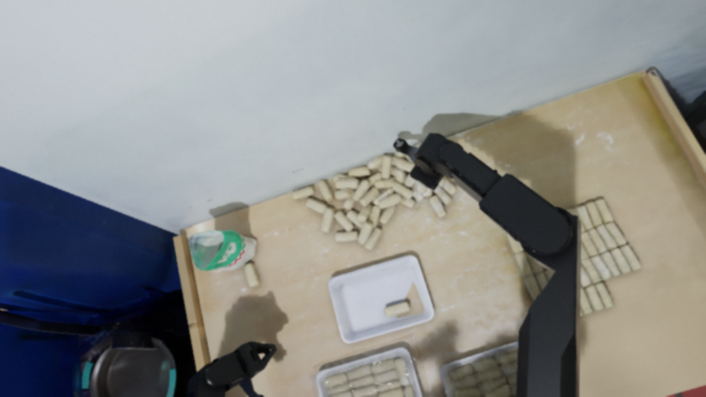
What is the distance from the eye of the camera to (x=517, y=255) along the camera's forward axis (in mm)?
1164

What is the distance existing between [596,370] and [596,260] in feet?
0.839

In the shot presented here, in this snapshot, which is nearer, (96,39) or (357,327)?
(96,39)

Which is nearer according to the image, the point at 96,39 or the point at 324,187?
the point at 96,39

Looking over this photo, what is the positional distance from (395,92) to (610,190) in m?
0.637

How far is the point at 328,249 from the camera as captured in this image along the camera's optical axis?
1271mm

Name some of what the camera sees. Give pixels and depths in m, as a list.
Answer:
- white foam tray (356,308): 1.211 m

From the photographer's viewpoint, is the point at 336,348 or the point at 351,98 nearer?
the point at 351,98

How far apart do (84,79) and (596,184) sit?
45.46 inches

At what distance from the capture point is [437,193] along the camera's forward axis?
1.241 metres

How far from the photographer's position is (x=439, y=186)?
4.032ft

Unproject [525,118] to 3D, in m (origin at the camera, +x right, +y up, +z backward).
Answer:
(0.475, 0.222, -1.281)

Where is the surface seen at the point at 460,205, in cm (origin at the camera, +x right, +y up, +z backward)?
(28.7, -1.8, -124.4)

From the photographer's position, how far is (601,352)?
1091 millimetres

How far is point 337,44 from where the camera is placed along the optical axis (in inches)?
30.93

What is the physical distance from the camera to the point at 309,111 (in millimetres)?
960

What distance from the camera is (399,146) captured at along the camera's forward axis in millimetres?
1115

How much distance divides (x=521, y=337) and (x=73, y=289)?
1.145m
